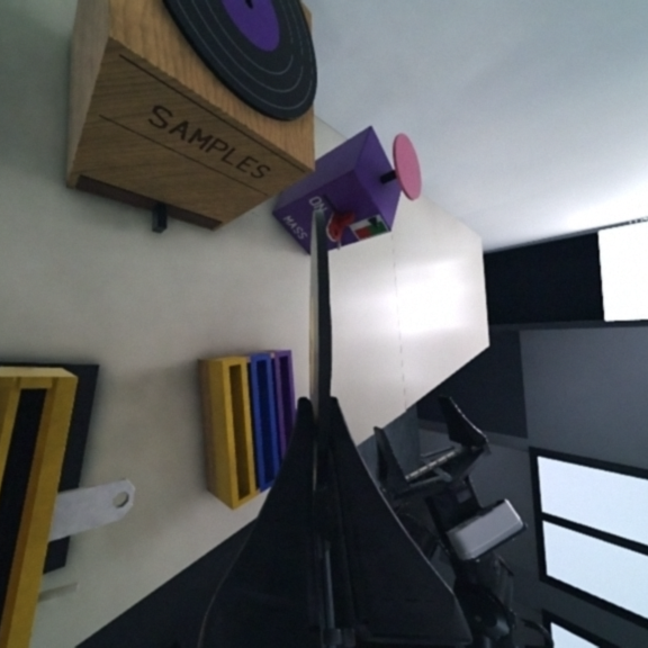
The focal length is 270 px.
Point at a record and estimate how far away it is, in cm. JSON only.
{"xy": [323, 321], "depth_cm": 8.9}
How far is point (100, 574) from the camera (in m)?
0.264
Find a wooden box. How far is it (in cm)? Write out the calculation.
Pixel: (192, 172)
Opposite edges: (68, 113), (313, 122)
Size in the image = √((313 - 68)² + (122 - 113)²) = 245 px
Real size ≈ 20.4 cm
Distance from the camera = focal length · real size / size in the image = 270 · 20.4 / 245 = 22.5 cm
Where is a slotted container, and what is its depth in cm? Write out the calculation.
Pixel: (262, 395)
Opposite edges: (244, 352), (254, 497)
Size in the image = √((254 - 244)² + (497 - 352)²) = 145 px
Real size ≈ 17.4 cm
Distance from the camera = focal length · real size / size in the image = 270 · 17.4 / 145 = 32.4 cm
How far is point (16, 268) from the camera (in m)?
0.235
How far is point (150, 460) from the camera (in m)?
0.301
